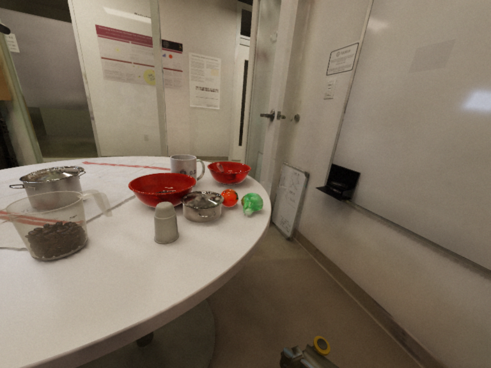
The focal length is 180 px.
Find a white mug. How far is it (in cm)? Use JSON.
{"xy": [181, 163], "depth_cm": 55.4}
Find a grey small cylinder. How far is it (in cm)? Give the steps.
Position in the image: (161, 218)
Edge pixels: (166, 202), (166, 244)
Size in the image = 244 - 202 = 42 px
True size: about 7.8 cm
Distance from the camera = focal length * true size / size in the image = 180 * 7.8 / 42 = 33.4 cm
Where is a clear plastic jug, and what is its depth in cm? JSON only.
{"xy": [57, 237], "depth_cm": 27.3}
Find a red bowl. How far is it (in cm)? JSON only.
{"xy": [142, 188], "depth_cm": 49.4}
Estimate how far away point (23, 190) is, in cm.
48.8
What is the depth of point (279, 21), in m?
1.268
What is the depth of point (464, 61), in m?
0.637
